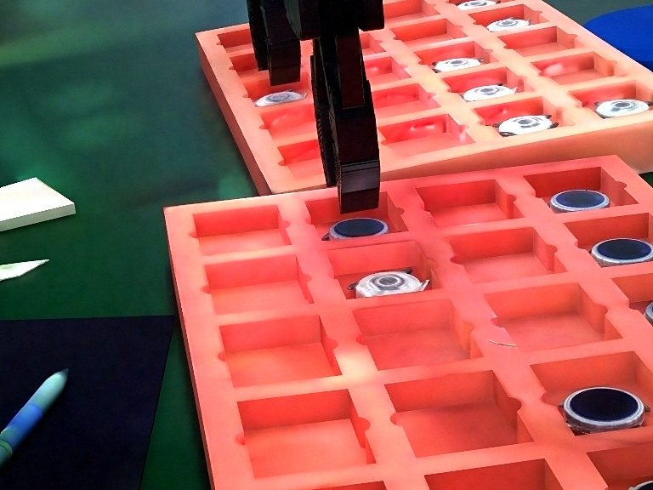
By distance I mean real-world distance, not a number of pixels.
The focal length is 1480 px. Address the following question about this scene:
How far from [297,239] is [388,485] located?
0.32 metres

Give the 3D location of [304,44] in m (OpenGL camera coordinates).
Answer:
(-0.021, 0.197, -1.453)

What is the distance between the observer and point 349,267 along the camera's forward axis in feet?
3.20

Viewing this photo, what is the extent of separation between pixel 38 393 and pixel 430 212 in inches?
13.08

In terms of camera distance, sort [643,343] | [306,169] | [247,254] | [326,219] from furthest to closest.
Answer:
[306,169]
[326,219]
[247,254]
[643,343]

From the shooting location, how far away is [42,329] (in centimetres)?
99.2

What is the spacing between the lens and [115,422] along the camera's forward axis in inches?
33.91

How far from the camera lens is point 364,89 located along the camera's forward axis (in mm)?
949

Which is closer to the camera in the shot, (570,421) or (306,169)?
(570,421)

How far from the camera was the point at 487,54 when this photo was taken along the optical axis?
4.464 feet

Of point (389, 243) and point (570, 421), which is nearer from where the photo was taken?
point (570, 421)

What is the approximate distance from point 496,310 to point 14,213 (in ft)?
1.52

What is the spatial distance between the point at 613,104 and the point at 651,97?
34 mm

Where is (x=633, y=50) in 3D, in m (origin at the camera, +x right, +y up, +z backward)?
(0.506, 0.320, -2.433)

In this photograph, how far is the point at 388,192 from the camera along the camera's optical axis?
106.1 cm

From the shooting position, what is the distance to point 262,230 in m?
1.06

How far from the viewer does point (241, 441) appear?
75.4 centimetres
